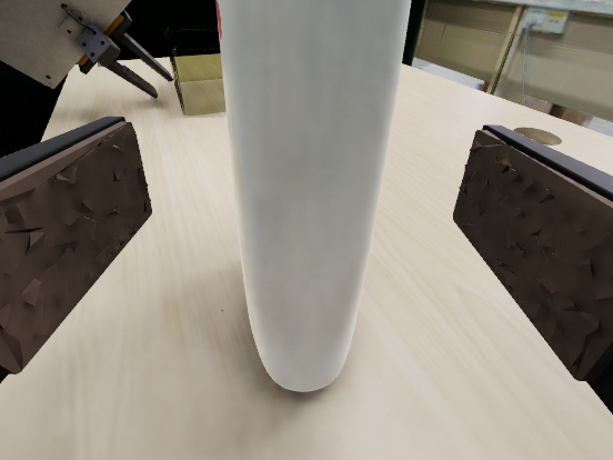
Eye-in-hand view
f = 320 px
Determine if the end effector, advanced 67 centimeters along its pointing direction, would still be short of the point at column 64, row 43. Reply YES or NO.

NO.

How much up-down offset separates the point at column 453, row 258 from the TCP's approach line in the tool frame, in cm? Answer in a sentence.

In the gripper's frame, the point at column 453, row 258 sits relative to its pointing line, up or down, at 10.4 centimeters down.

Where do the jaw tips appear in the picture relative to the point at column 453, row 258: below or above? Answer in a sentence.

The jaw tips appear above the point at column 453, row 258 in the picture.

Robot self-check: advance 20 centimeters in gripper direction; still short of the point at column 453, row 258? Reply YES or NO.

NO.

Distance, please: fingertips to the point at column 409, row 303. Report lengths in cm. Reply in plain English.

Distance from the fingertips to the point at column 409, row 303: 13.6 centimeters.

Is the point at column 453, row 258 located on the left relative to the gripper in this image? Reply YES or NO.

NO.

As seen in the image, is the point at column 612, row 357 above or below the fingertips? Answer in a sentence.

In the image, the point at column 612, row 357 is below the fingertips.

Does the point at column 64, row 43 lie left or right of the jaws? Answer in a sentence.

The point at column 64, row 43 is positioned to the gripper's left.

